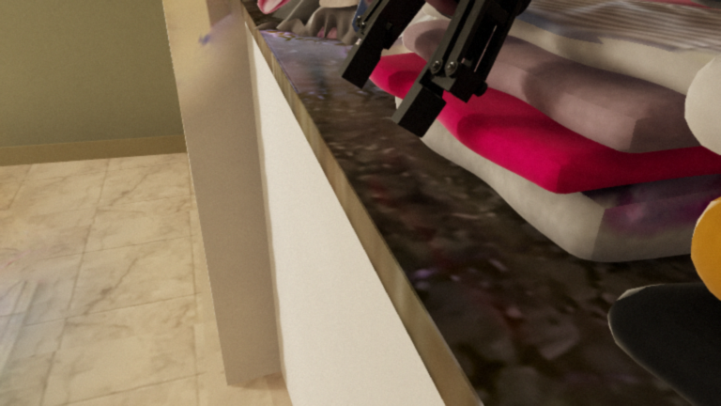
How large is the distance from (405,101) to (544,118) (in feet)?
0.196

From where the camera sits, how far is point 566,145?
0.670 feet

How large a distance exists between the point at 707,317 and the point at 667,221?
0.099 m

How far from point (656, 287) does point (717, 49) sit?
0.099 metres

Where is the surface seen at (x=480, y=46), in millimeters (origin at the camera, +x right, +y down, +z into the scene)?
(50, -66, 226)

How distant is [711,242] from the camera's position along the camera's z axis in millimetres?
110

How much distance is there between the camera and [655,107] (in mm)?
183

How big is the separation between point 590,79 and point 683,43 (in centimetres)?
3.4

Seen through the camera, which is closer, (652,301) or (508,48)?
(652,301)

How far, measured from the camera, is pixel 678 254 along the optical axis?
0.218m

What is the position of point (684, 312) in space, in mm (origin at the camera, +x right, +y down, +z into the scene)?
(73, 24, 121)

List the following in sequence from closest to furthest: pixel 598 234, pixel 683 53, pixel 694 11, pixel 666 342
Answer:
pixel 666 342, pixel 683 53, pixel 598 234, pixel 694 11

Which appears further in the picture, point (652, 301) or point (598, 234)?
point (598, 234)

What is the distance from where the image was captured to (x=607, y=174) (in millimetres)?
198

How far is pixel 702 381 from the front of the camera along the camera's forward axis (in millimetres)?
112

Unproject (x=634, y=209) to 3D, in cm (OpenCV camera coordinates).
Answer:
(10.4, 0.2, 20.4)

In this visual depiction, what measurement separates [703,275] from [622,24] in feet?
0.480

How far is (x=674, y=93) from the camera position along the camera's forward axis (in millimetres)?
193

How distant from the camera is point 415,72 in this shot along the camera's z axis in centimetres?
29.8

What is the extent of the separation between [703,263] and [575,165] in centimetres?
8.6

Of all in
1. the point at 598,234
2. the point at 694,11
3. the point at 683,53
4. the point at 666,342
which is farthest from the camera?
the point at 694,11

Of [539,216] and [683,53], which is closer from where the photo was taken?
[683,53]

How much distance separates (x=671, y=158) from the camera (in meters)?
0.202
